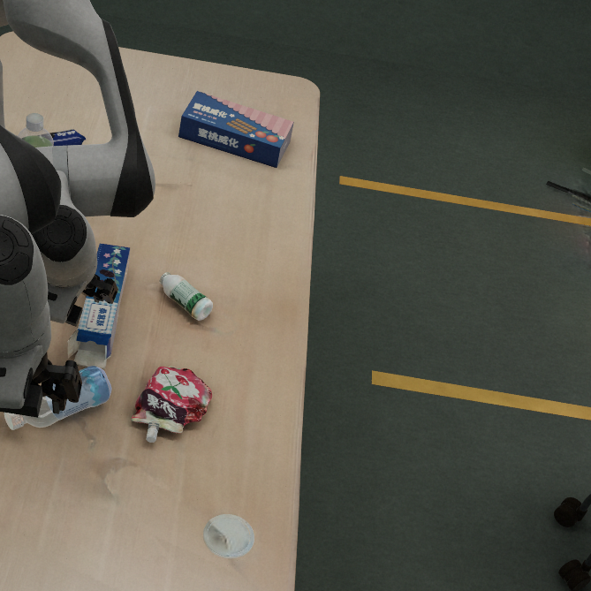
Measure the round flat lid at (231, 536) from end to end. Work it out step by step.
Real size ≈ 7.4 cm
Opposite edges: (203, 536), (254, 536)
Apparent size = 254 − 203 = 51 px
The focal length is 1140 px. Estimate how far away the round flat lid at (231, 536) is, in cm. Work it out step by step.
Depth = focal length × real size ÷ apparent size = 1140 × 7.4 ÷ 51 = 165.4 cm
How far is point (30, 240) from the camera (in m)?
1.071
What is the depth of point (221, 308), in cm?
194.4
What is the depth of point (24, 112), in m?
2.235
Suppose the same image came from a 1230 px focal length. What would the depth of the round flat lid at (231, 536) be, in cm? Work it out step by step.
Depth = focal length × real size ÷ apparent size = 1230 × 7.4 ÷ 51 = 178.5 cm
